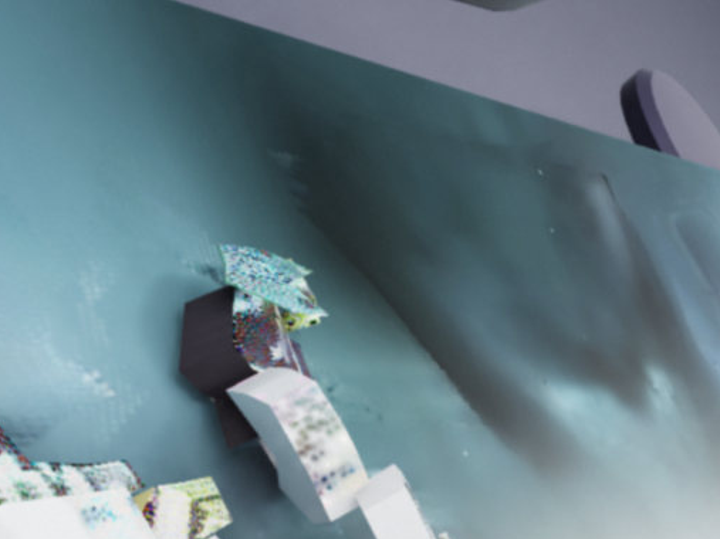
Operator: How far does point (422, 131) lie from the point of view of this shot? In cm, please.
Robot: I'd estimate 80.5 cm.
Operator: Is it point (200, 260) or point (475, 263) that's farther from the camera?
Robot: Point (475, 263) is more distant.
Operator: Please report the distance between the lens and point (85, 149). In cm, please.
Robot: Its depth is about 55.8 cm.
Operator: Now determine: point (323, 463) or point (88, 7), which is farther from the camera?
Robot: Point (88, 7) is the farther one.
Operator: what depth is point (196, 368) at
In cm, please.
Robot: Maybe 52.7 cm.
